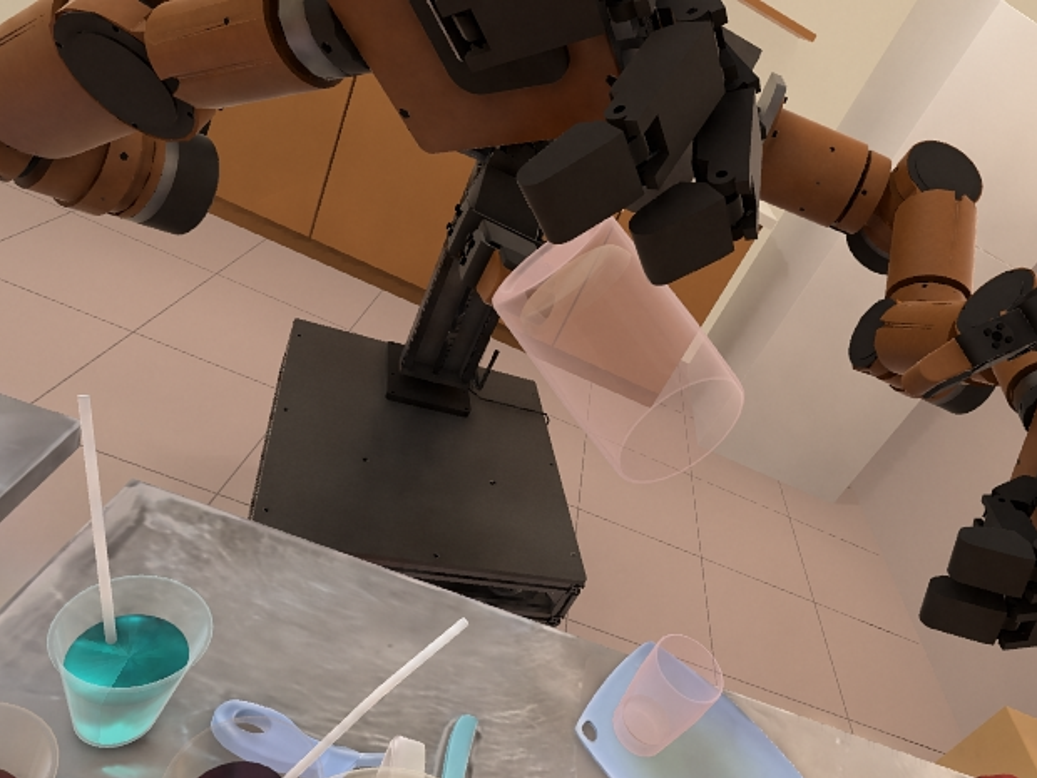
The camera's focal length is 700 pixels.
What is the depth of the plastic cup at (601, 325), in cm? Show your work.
Physical span ≈ 9.8 cm
Edges: (542, 245), (701, 458)
Span in the image = √((701 − 542)² + (458 − 245)²) = 266 px
Distance = focal length × physical span ÷ span in the image = 700 × 9.8 ÷ 266 = 25.8 cm
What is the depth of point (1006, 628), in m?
0.327
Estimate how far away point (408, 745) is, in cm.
36.7
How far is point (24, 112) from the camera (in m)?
0.461
